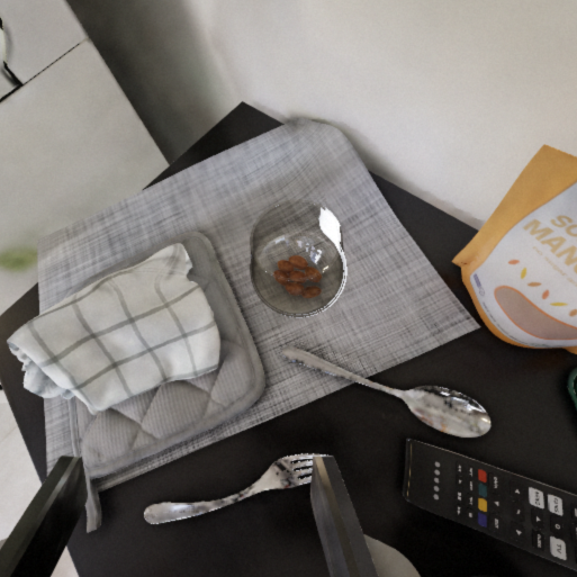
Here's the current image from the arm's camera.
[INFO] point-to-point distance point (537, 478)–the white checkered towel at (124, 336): 345 millimeters
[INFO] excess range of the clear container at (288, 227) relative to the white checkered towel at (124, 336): 49 millimeters
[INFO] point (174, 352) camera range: 281 millimeters
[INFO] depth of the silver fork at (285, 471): 283 millimeters
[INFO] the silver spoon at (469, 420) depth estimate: 288 millimeters
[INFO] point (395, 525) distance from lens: 276 millimeters
